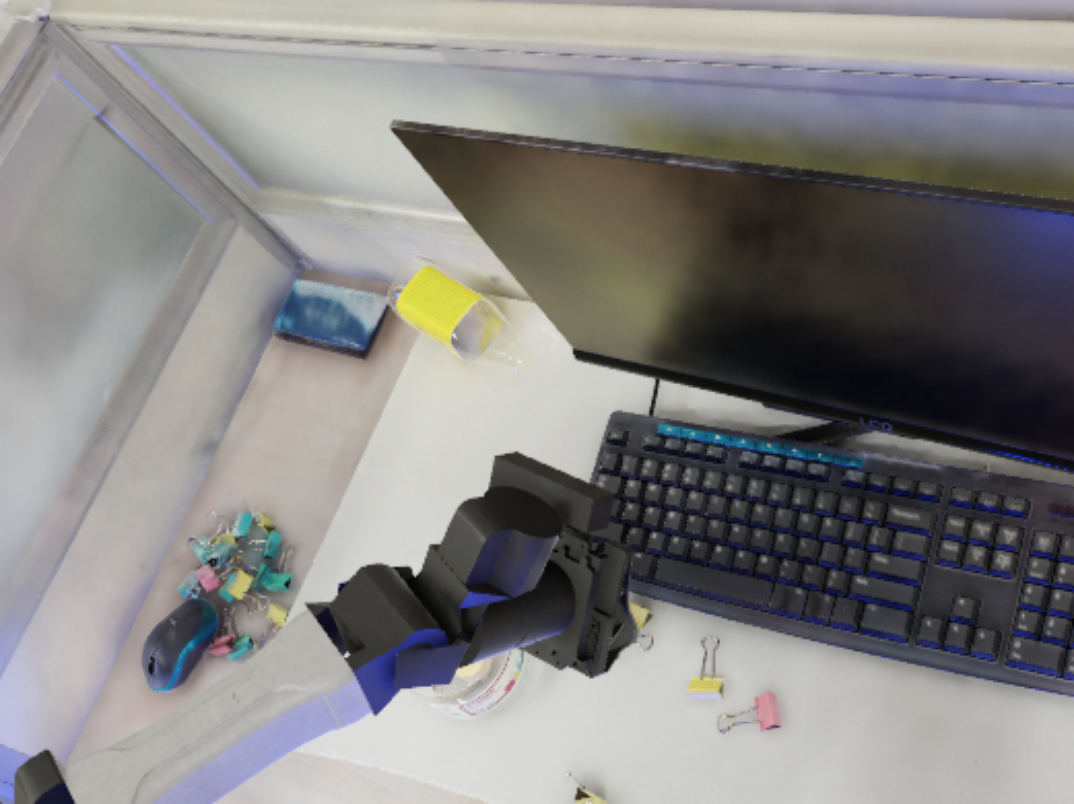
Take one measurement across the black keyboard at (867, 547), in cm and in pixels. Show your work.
Real span ≈ 15.0 cm
Opposite edges: (849, 649), (885, 455)
Span in pixels = sqrt((885 - 849)^2 + (649 - 455)^2) = 197 px
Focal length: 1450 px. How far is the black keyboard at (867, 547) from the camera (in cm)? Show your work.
Distance = focal length * real span / span in pixels = 1450 * 15.0 / 197 = 110.4 cm
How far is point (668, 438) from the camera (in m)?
1.207
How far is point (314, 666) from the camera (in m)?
0.906
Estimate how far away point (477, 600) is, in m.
0.946
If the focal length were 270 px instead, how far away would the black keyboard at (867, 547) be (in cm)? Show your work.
Distance = focal length * real span / span in pixels = 270 * 15.0 / 197 = 20.6 cm
